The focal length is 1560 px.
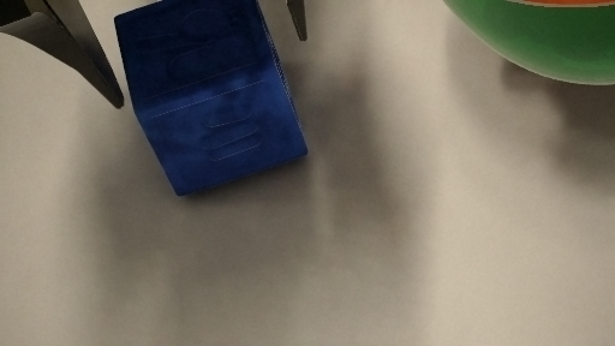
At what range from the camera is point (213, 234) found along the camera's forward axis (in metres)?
0.592

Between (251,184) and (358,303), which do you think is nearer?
(358,303)

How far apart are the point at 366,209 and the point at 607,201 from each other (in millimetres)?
88

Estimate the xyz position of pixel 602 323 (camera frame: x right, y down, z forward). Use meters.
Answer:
(0.100, 0.051, 0.531)

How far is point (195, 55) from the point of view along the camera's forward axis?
575 millimetres

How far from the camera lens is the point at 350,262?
570mm

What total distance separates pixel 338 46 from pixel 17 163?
14.0 centimetres

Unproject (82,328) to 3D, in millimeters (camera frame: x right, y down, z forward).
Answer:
(-84, 58, 579)

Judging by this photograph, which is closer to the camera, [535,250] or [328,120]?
[535,250]

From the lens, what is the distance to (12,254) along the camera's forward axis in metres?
0.609

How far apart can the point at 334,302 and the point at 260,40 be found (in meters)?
0.100

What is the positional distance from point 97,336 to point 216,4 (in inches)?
5.21

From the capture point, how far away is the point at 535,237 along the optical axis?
55.8cm

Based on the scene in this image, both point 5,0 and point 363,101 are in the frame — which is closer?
point 5,0

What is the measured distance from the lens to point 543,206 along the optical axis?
0.565 metres

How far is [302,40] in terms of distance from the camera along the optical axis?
59.3 centimetres

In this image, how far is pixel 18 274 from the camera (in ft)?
1.974

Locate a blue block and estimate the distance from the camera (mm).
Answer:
(199, 96), 565 mm
